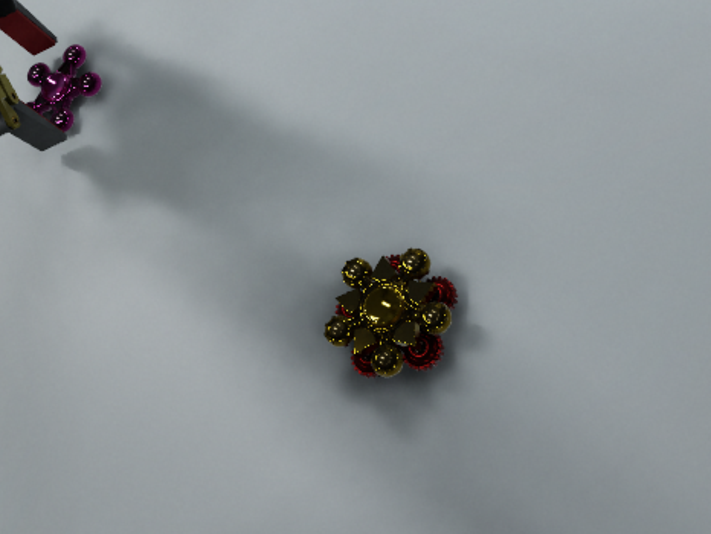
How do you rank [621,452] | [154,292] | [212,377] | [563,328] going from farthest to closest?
[154,292], [212,377], [563,328], [621,452]

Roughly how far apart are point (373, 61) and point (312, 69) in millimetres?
45

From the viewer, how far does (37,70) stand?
782mm

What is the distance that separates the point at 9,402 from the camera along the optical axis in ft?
2.29

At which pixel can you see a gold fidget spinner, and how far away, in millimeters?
(392, 305), 576 millimeters

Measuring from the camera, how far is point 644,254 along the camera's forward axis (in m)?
0.56

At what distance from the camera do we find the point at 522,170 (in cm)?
60.3

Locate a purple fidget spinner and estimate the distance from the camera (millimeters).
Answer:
(60,99), 763 millimeters

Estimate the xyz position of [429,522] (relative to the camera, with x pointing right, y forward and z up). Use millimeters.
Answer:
(39, 554, -136)

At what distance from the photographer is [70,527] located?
0.64m

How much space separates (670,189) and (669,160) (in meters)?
0.02

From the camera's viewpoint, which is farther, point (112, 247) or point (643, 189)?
point (112, 247)

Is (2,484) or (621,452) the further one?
(2,484)

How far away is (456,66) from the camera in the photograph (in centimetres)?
64.5

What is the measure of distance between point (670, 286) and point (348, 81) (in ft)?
0.82

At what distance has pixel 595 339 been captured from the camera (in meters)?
0.55

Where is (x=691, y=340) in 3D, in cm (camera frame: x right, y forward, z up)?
(17.0, 53.2, -3.7)

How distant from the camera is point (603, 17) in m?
0.61

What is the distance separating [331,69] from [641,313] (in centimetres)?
26.5
